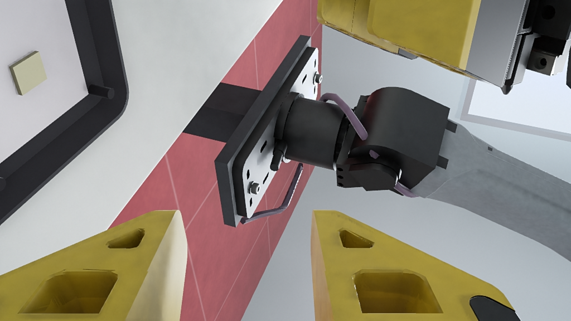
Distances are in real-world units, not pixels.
distance the spot at pixel column 371, row 117 and the spot at pixel column 149, row 252 -> 39.8 cm
checking depth order, the spot at pixel column 149, row 252 or the spot at pixel column 535, row 206 nearer the camera? -> the spot at pixel column 149, row 252
How far is it from the spot at pixel column 391, row 297 over to the spot at pixel column 24, row 89? -> 17.3 cm
Say the depth of the spot at pixel column 24, row 89. -> 20.6 cm
Distance, the spot at pixel column 406, row 251 to the spot at pixel column 535, row 206? -> 42.2 cm
What depth would a depth sensor at the camera report for the spot at pixel column 31, row 17? -> 20.3 cm
Need the farther of the spot at pixel column 371, row 117 and the spot at pixel column 391, row 297 from the camera. -> the spot at pixel column 371, row 117
Report the depth value at the spot at pixel column 406, row 251. -> 8.7 cm
